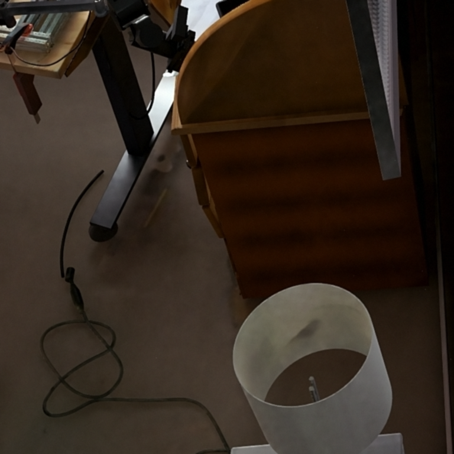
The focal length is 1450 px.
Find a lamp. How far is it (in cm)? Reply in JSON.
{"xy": [353, 415], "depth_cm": 245.1}
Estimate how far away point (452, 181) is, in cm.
424.9
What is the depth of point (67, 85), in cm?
478.8
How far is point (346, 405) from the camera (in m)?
2.414
